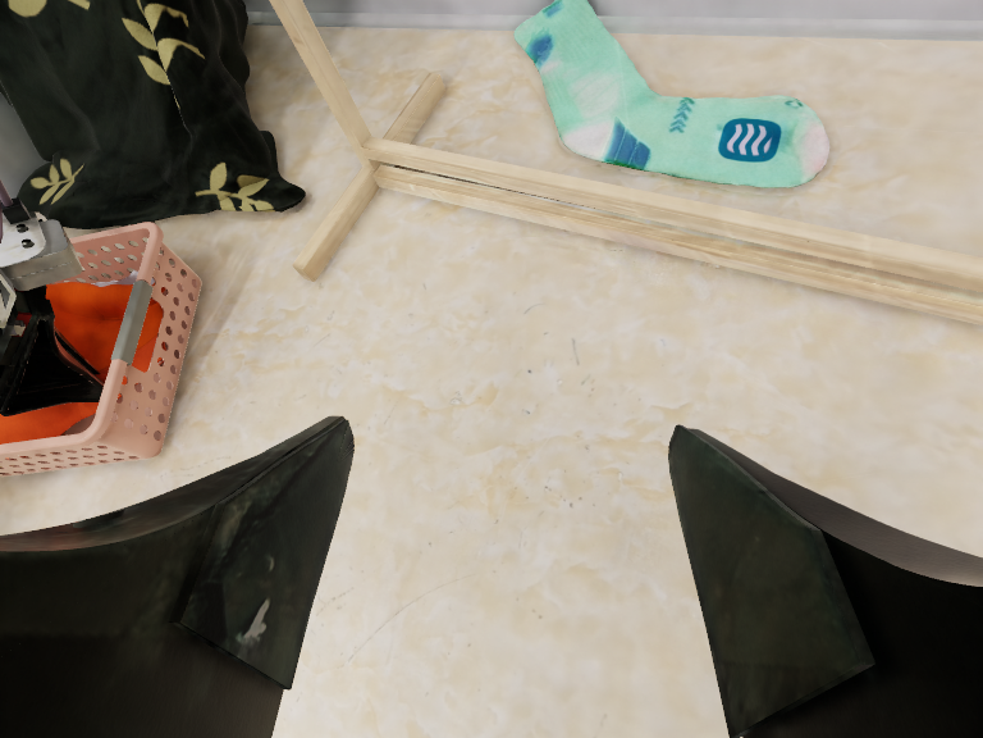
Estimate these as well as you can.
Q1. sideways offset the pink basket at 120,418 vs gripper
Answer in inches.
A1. 12.1 inches left.

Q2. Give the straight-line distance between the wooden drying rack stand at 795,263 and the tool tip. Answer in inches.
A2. 14.0 inches.

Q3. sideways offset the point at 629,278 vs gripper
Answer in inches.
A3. 3.9 inches right.

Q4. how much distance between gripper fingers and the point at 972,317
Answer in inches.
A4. 15.7 inches.

